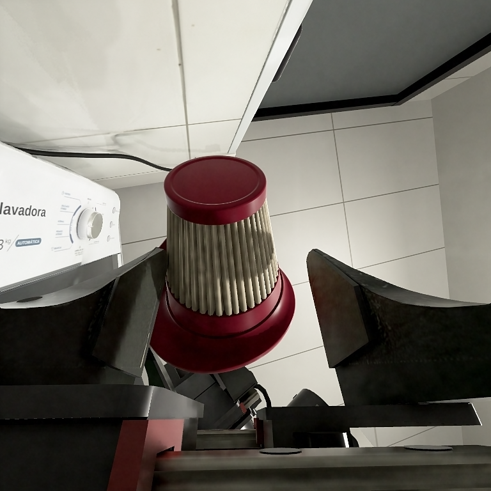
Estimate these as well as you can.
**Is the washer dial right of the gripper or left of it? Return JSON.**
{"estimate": "left"}

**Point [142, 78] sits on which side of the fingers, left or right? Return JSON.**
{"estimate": "left"}

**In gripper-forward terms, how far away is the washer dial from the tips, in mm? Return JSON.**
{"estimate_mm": 214}

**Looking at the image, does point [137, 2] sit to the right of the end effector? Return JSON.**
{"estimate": false}

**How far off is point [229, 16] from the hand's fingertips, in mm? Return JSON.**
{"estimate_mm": 241}

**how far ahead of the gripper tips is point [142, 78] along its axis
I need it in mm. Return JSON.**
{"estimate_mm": 264}

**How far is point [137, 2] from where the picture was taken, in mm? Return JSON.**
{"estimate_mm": 203}

